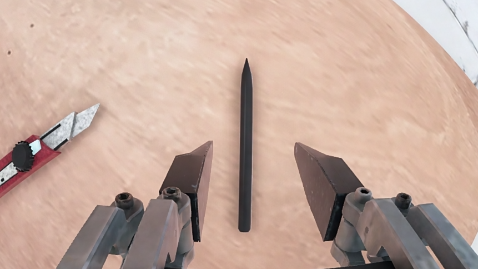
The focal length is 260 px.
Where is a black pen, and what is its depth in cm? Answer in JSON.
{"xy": [246, 135], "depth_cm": 17.7}
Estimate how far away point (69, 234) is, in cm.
17.5
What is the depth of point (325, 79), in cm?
19.2
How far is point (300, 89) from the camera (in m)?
0.19
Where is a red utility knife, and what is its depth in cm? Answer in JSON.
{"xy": [27, 151], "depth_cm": 16.5}
